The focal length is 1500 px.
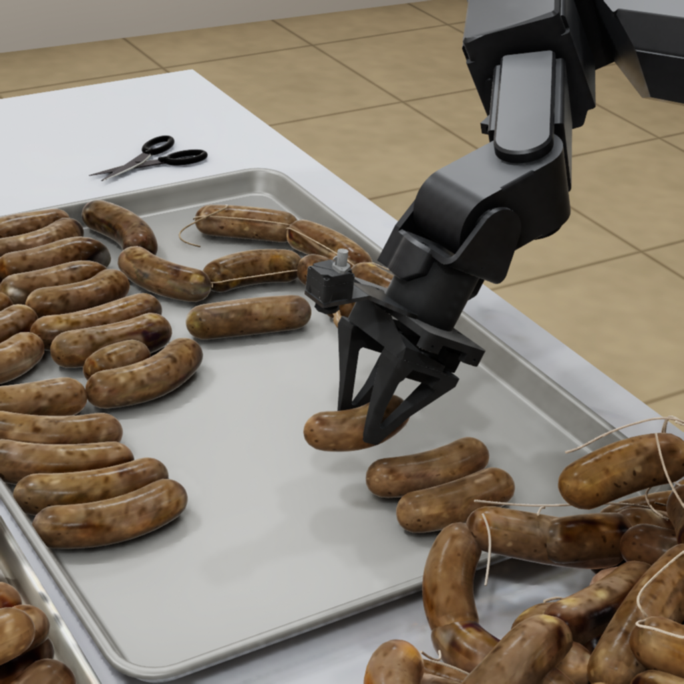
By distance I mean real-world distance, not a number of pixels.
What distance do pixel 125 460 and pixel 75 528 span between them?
0.090 m

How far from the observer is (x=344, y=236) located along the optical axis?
144.5cm

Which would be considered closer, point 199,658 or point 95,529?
point 199,658

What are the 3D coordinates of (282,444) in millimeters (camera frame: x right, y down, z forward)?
(-47, 81, 1189)

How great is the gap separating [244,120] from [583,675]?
1022 mm

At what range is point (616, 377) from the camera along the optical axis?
2739 mm

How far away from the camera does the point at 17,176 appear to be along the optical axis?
5.271 feet

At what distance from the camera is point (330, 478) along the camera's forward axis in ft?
3.779

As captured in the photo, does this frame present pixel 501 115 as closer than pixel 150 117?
Yes

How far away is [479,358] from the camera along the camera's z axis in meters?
1.092

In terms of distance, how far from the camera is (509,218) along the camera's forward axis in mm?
1067

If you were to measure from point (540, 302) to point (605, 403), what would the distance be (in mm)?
1716

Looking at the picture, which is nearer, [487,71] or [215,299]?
[487,71]

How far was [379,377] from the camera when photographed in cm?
108.4

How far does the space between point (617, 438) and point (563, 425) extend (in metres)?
0.058

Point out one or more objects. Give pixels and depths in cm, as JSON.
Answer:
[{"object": "brown raw sausage", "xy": [100, 221], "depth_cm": 146.9}]

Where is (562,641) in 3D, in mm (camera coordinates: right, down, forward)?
(131, 178, 895)

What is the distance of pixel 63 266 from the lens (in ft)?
4.463
